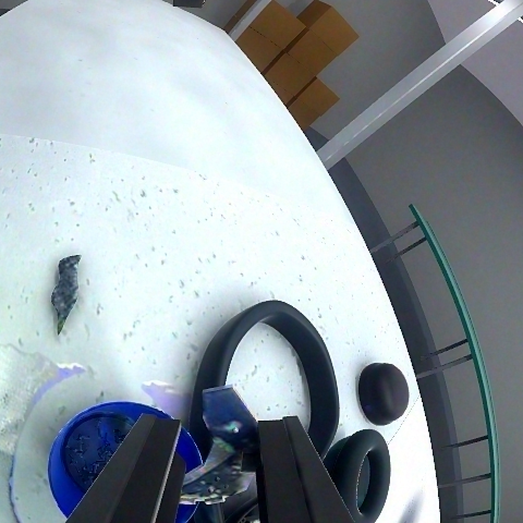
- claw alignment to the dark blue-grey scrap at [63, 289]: 9.4 cm to the left; 3.7 cm up
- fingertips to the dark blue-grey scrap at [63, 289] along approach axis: 6.8 cm
